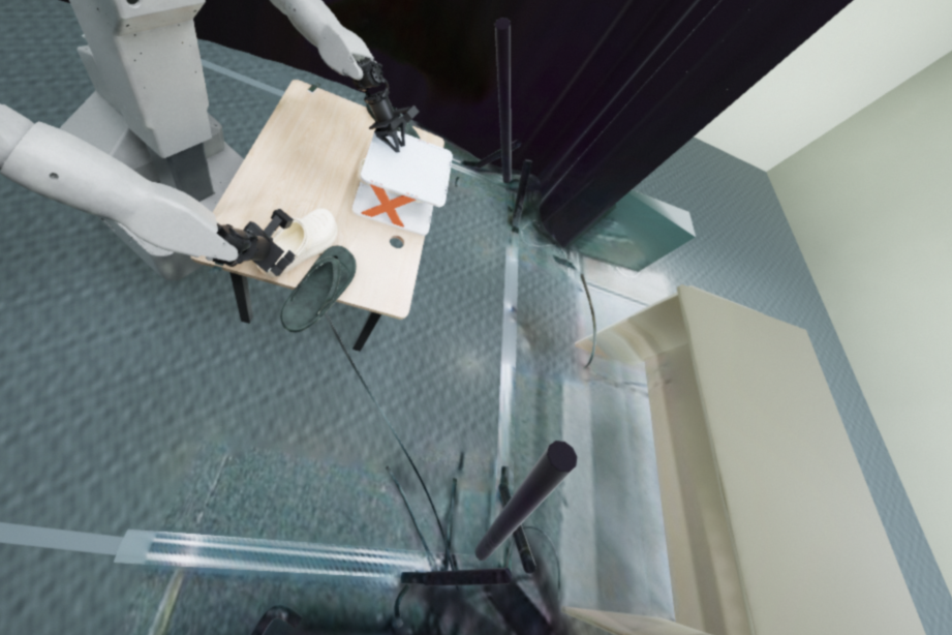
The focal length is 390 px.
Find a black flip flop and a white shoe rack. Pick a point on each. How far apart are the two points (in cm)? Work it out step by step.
Black flip flop: pixel (320, 294), depth: about 104.4 cm
White shoe rack: pixel (406, 174), depth: about 115.9 cm
Difference across the image: about 41.6 cm
Depth difference = 115.9 - 104.4 = 11.5 cm
Total distance = sqrt(difference across the image^2 + depth difference^2) = sqrt(41.6^2 + 11.5^2) = 43.2 cm
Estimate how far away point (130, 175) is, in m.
0.649
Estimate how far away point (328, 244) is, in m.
1.119
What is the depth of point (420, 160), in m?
1.205
